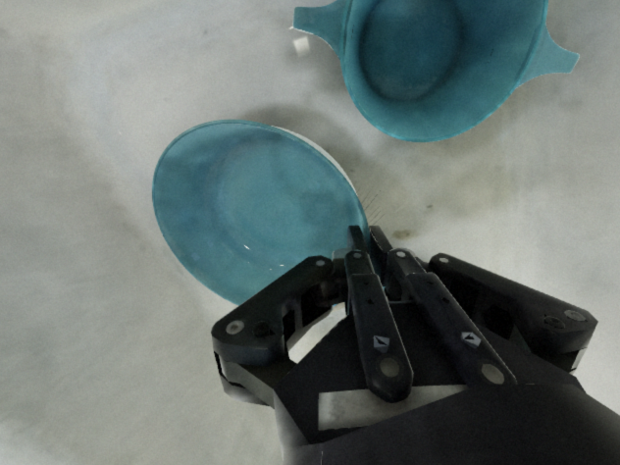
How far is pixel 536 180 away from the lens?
197mm

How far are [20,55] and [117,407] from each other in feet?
0.779

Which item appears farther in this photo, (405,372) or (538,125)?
(538,125)

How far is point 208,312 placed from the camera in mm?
315

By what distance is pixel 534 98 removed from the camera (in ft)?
0.568

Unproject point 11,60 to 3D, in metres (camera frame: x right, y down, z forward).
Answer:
(-0.171, -0.100, 0.166)

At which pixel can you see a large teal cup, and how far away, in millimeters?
(421,68), 178 millimeters

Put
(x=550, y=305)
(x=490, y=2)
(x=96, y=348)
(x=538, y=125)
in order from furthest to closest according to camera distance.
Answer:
(x=96, y=348) → (x=538, y=125) → (x=490, y=2) → (x=550, y=305)

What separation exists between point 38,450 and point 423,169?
31.5 centimetres

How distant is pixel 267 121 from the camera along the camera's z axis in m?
0.215

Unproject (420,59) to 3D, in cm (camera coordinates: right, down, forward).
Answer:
(7.8, -12.1, 17.5)

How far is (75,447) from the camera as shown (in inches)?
7.28

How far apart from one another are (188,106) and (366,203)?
6.62 inches

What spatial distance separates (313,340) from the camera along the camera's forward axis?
358mm

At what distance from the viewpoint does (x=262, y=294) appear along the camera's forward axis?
0.334 ft

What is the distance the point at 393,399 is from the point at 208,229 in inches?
7.68

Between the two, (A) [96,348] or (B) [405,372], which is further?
(A) [96,348]

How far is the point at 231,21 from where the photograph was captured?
7.01 inches
